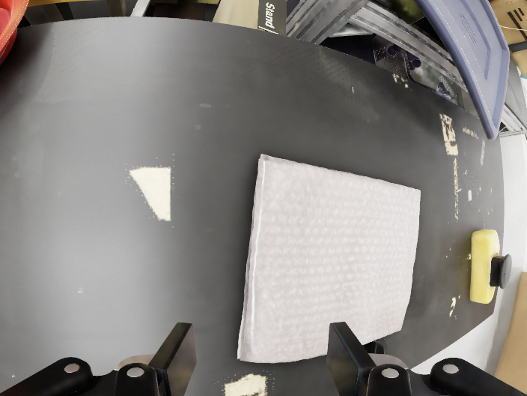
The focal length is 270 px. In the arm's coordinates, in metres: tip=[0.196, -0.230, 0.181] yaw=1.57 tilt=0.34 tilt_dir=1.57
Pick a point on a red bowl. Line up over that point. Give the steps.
Red bowl: pixel (2, 55)
Where the gripper would land: (208, 269)
Error right in the image ≈ -0.243 m
Error up in the image ≈ 0.224 m
Image right, in the arm's axes = (cos(yaw), sin(yaw)) = (cos(1.57), sin(1.57)) = (0.001, 1.000)
Image up, in the arm's axes = (-sin(yaw), cos(yaw)) = (-1.000, 0.001)
Move = error right * image right + error up * image up = -0.243 * (0.001, 1.000) + 0.224 * (-1.000, 0.001) = (-0.224, -0.243) m
Goal = tip + move = (0.196, -0.230) + (-0.224, -0.243) = (-0.028, -0.473) m
Distance to move = sqrt((-0.224)^2 + (-0.243)^2) = 0.330 m
Already lined up (within 0.02 m)? 0.330 >= 0.02, so no
